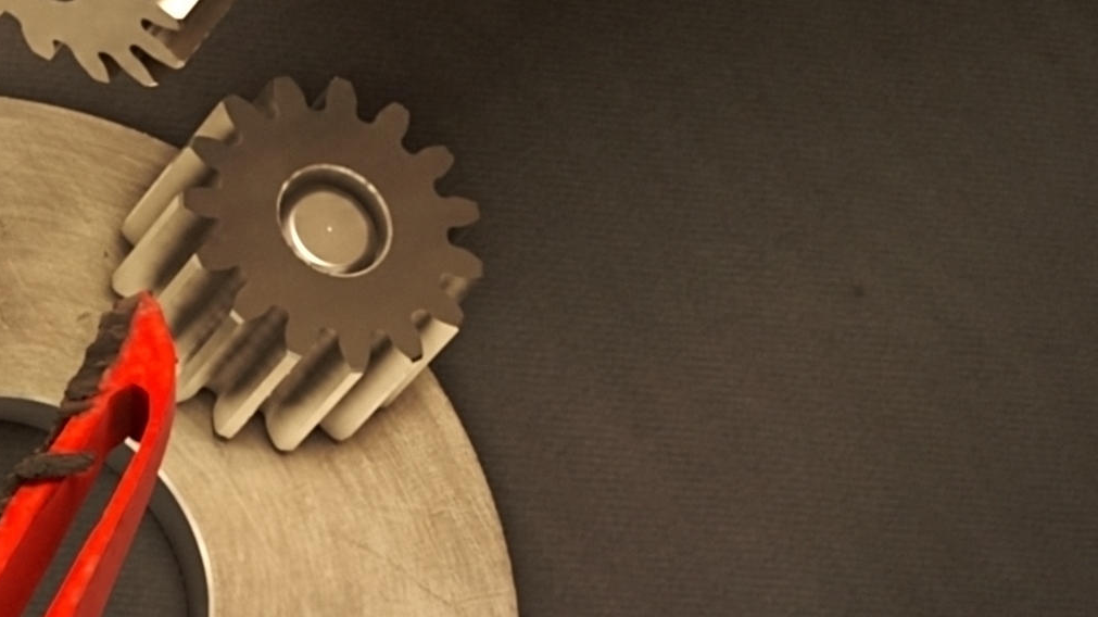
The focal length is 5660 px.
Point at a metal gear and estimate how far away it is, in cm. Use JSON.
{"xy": [327, 353], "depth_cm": 72.1}
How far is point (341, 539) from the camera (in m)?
0.736
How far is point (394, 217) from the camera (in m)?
0.730
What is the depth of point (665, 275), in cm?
78.6
